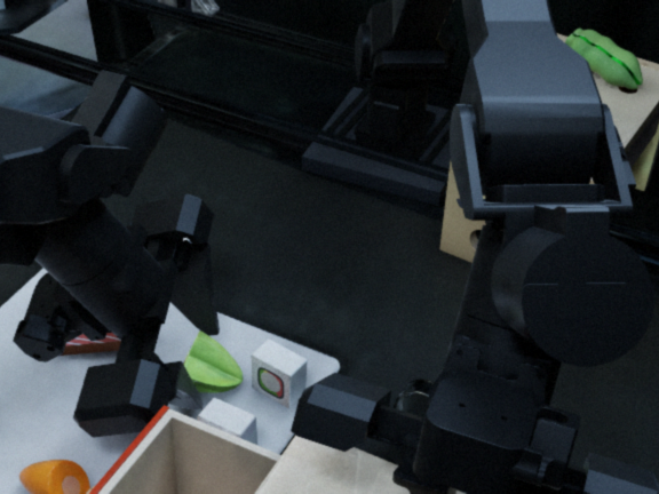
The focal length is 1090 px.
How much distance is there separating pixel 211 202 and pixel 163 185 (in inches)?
2.12

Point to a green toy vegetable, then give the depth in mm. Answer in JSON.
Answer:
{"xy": [619, 52], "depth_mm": 951}

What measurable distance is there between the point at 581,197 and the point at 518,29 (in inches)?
4.21

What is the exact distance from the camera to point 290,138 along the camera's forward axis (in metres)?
1.094

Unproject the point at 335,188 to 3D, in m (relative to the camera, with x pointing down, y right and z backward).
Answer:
(-0.056, 0.006, -1.044)

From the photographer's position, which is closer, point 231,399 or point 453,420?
point 453,420

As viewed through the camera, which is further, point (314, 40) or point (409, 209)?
point (314, 40)

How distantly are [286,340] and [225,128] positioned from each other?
320 mm

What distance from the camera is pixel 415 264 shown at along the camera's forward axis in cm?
96.2

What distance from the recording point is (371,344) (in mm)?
884

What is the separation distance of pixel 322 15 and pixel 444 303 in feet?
1.465

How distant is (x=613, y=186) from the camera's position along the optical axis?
20.67 inches

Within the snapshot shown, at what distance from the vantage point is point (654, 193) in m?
1.056

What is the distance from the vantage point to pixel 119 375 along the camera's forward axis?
0.719 meters

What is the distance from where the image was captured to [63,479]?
73.3 cm

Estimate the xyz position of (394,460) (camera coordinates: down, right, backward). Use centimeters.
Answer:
(15.4, 4.7, -79.0)

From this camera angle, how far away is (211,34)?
1.266 meters
